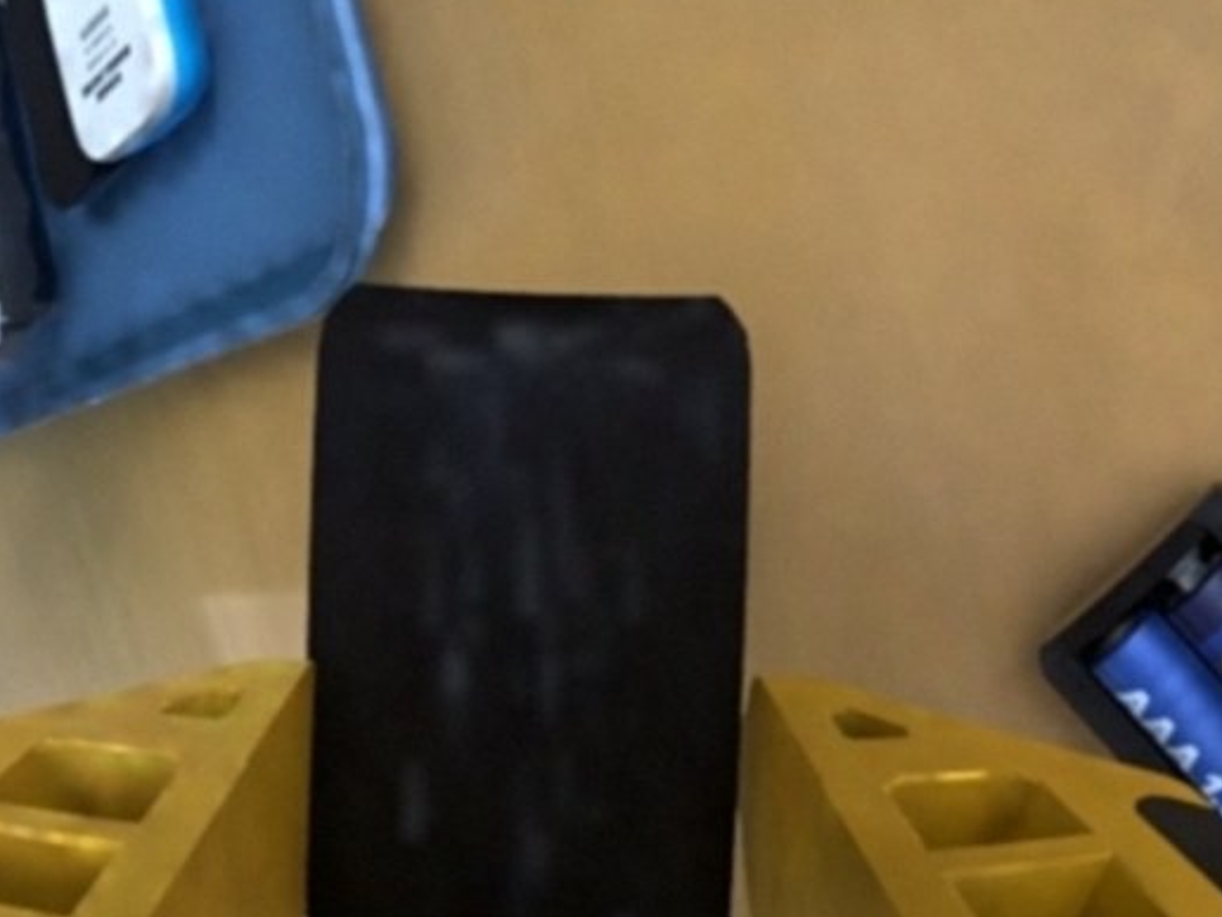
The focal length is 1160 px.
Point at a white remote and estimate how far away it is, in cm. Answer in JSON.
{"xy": [117, 29], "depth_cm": 22.5}
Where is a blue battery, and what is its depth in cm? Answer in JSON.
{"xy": [1199, 707], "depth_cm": 11.6}
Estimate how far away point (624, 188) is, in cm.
17.5
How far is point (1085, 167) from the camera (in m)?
0.13
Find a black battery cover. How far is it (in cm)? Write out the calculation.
Pixel: (550, 664)
Edge pixels: (308, 608), (745, 621)
Apparent size = √((745 - 308)² + (621 - 608)²) = 437 px
Real size ≈ 3.6 cm
Depth = focal length · real size / apparent size = 1160 · 3.6 / 437 = 9.6 cm
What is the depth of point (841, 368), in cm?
15.5
